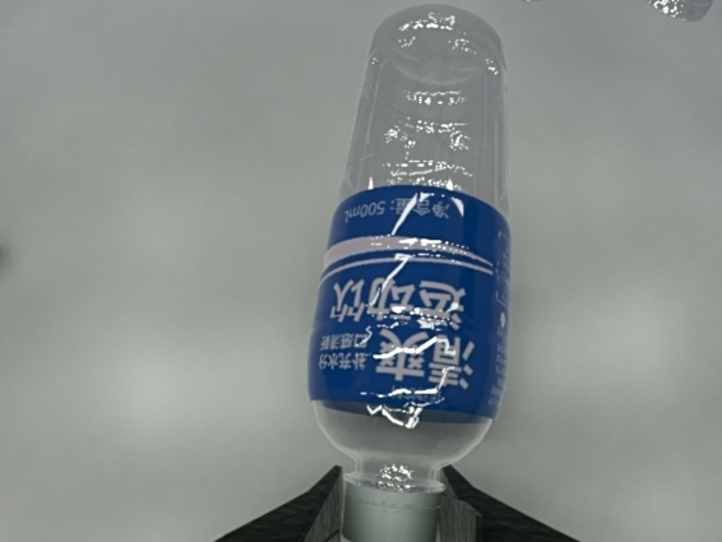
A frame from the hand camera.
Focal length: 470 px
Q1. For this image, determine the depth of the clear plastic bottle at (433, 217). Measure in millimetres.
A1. Around 137 mm.

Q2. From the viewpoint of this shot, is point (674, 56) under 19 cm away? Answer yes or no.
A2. no

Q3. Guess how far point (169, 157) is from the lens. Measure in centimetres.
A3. Its depth is about 25.1 cm.

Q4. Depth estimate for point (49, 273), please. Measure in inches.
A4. About 9.2 in from the camera.

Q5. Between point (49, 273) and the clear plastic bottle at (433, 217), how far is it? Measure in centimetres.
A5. About 22.4 cm.

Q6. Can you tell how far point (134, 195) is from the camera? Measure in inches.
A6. Looks like 9.6 in.

